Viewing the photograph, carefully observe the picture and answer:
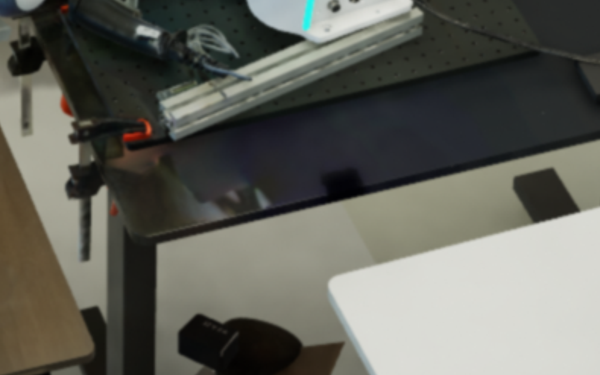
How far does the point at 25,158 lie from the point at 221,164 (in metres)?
1.162

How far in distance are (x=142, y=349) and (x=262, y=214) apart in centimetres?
57.9

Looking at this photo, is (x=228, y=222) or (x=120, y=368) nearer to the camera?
(x=228, y=222)

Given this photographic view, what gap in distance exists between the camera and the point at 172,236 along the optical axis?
14.333ft

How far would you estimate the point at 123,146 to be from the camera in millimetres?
4471

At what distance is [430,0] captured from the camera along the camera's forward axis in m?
4.688

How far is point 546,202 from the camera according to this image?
5.434 m

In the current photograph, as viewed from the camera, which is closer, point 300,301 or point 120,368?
point 120,368

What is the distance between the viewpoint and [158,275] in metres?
5.382

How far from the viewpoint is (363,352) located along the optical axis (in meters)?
4.297

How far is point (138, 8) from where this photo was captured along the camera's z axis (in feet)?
15.258

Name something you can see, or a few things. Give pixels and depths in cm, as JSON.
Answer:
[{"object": "black cylinder", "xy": [82, 5], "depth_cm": 458.2}]

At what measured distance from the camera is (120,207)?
4.390 m

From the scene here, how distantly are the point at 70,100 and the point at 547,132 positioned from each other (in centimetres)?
63.6

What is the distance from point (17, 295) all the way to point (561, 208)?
1312 millimetres

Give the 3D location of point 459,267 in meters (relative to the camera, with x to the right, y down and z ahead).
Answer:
(0.207, 0.104, 4.408)

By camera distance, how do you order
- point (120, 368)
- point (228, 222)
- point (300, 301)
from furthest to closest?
point (300, 301), point (120, 368), point (228, 222)

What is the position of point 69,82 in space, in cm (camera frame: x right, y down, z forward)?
(-30.9, -14.0, 455.6)
